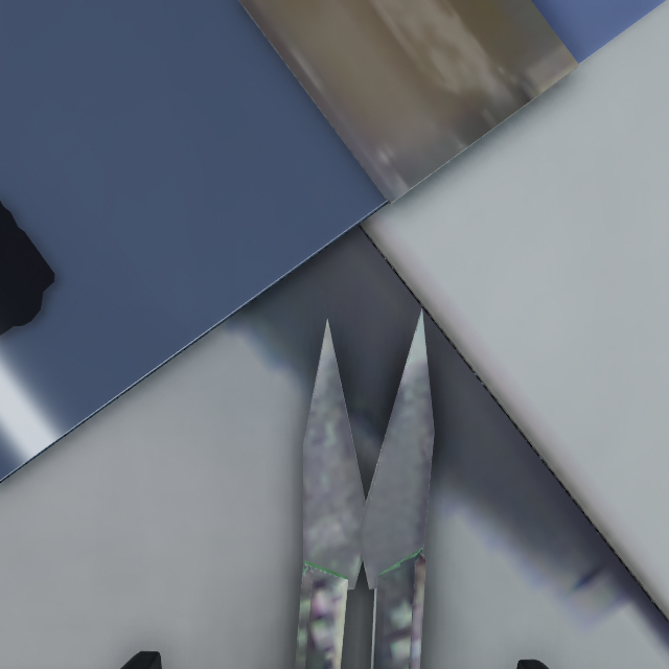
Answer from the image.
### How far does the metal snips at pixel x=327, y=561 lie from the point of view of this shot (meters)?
0.111 m.

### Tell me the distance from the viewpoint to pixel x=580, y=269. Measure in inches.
4.6 in.

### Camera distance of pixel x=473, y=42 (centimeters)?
11.5 cm.

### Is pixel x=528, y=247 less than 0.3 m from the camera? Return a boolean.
True

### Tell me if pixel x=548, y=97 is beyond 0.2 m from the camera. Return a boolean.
False

